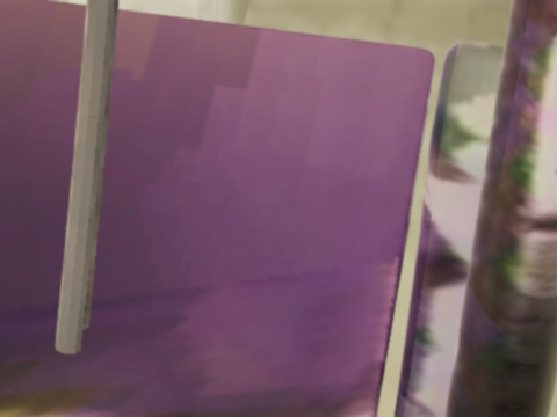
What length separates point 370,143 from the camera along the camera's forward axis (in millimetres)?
1147

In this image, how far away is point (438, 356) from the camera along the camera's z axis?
41.35 inches

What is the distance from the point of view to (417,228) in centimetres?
211.6

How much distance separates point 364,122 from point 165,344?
143 mm

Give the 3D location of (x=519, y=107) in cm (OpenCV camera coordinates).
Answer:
(7.4, -3.1, 83.2)

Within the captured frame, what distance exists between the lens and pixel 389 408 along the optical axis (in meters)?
2.013

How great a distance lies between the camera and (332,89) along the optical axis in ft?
3.819

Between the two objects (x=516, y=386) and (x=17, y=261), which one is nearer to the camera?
(x=516, y=386)

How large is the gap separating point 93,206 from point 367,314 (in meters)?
0.400

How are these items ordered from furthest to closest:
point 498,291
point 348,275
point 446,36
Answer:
point 446,36
point 348,275
point 498,291

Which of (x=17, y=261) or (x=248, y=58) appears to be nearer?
(x=17, y=261)

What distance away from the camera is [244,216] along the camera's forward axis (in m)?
1.121

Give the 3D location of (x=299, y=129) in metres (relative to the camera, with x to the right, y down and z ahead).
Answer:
(0.009, -0.034, 1.150)

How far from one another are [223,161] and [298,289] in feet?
0.237

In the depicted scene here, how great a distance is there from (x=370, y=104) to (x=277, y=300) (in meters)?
0.111

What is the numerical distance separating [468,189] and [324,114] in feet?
0.714

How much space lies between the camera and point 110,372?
3.513 ft

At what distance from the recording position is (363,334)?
1.087 meters

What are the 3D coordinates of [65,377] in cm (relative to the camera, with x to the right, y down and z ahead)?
(-8.4, 6.7, 106.9)

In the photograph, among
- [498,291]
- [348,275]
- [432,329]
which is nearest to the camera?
[498,291]

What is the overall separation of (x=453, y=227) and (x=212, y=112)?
20.4cm

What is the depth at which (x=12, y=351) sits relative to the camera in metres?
1.075

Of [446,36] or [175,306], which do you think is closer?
[175,306]
